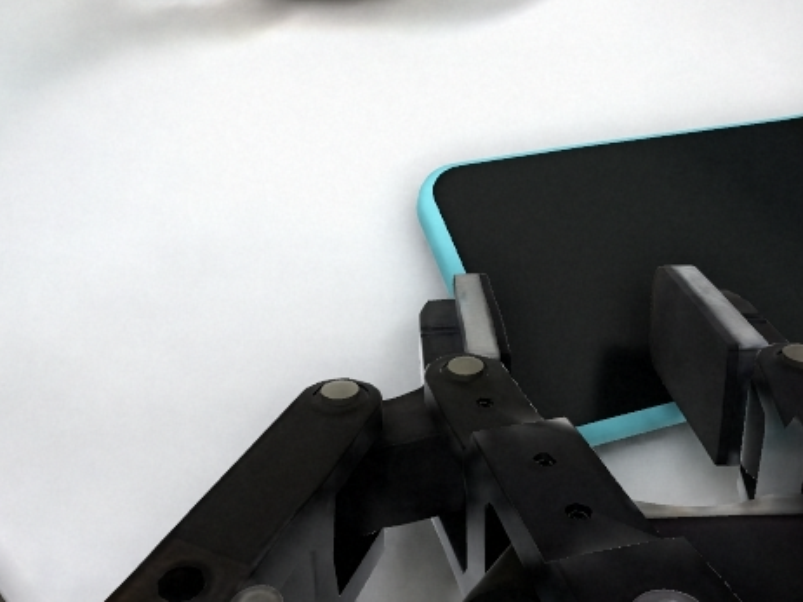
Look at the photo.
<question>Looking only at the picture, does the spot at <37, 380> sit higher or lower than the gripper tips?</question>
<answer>The spot at <37, 380> is lower in the picture.</answer>
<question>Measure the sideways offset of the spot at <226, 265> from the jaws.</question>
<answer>For the spot at <226, 265>: 71 mm left.</answer>
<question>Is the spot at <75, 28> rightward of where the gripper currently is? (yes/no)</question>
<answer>no</answer>
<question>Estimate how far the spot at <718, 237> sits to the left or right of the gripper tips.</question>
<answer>Estimate: 39 mm right.</answer>
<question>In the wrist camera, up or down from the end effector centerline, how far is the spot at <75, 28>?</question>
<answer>Just 48 mm up.</answer>
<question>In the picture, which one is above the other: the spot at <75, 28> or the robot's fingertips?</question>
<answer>In the picture, the spot at <75, 28> is above the robot's fingertips.</answer>
